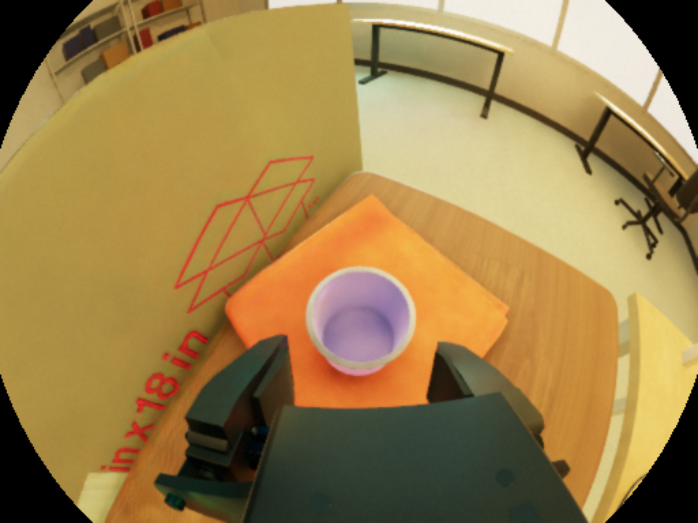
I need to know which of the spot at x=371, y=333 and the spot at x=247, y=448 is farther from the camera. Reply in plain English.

Looking at the spot at x=371, y=333 and the spot at x=247, y=448, the one further back is the spot at x=371, y=333.

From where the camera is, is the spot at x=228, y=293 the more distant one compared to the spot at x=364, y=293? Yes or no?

yes

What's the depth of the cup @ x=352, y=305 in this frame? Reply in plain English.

The cup @ x=352, y=305 has a depth from the camera of 15.6 centimeters.

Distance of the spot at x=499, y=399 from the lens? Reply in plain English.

The depth of the spot at x=499, y=399 is 2.2 centimeters.

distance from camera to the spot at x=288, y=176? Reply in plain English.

The distance from the camera to the spot at x=288, y=176 comes out to 17.5 centimeters.

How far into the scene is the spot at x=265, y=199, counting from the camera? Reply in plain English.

The scene depth at the spot at x=265, y=199 is 16.4 centimeters.

